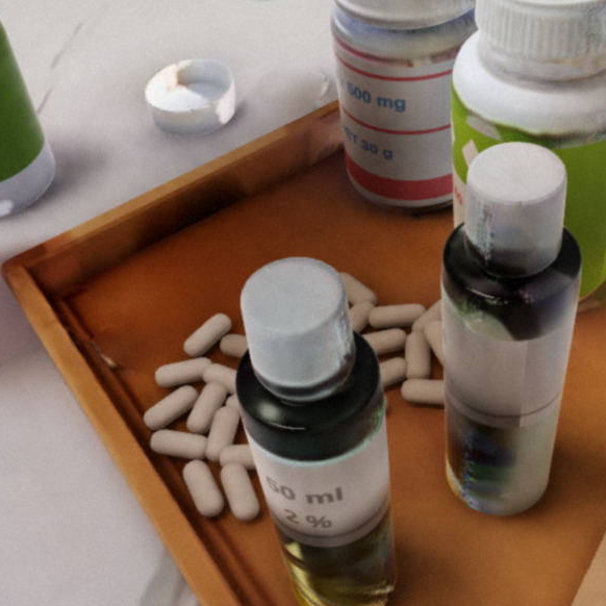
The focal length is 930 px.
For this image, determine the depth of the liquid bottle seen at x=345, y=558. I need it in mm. ~209 millimeters
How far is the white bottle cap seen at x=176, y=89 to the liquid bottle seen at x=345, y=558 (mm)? ~268 millimeters
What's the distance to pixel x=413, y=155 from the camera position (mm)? ~315 millimeters
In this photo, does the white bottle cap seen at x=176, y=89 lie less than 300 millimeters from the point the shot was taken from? nope
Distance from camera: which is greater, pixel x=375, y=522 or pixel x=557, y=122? pixel x=557, y=122
